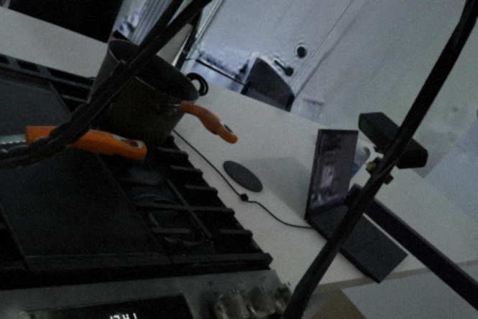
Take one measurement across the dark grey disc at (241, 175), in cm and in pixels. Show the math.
Real span ≈ 11.2 cm
Endpoints: (223, 163), (262, 189)
Apparent span = √((262 − 223)² + (189 − 163)²) = 47 px
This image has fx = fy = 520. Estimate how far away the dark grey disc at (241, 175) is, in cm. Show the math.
Distance from the camera = focal length × real span / apparent span = 520 × 11.2 / 47 = 123.9 cm
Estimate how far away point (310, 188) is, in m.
1.237
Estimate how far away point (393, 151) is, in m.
0.195
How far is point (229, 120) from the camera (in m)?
1.557
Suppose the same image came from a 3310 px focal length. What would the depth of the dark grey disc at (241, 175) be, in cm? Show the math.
Distance from the camera = focal length × real span / apparent span = 3310 × 11.2 / 47 = 788.8 cm
